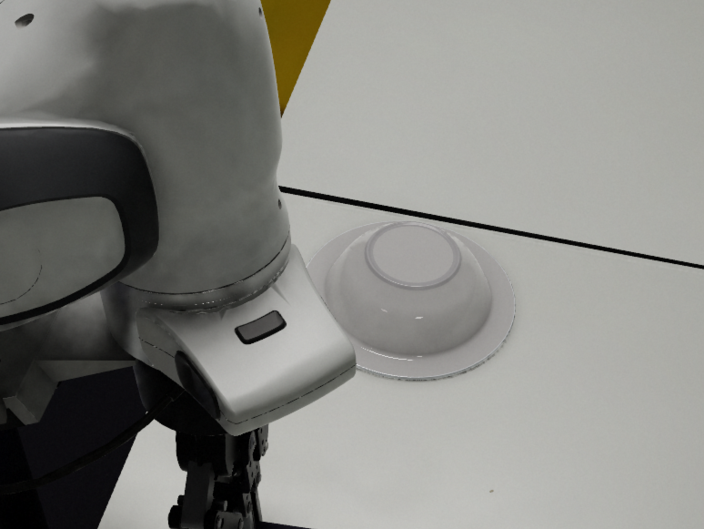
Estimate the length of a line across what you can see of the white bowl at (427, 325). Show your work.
Real size ≈ 13.0 cm
Edge pixels: (380, 222), (458, 373)
Size in the image = √((458 − 380)² + (373 − 222)²) = 170 px
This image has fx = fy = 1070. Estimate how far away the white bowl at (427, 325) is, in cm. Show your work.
Distance from the camera = focal length × real size ÷ size in the image = 1070 × 13.0 ÷ 170 = 81.8 cm
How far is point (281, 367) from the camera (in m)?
0.446
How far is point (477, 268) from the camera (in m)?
0.815
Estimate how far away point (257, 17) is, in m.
0.398
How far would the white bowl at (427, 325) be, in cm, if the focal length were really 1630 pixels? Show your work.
Distance from the camera = focal length × real size ÷ size in the image = 1630 × 13.0 ÷ 170 = 124.6 cm
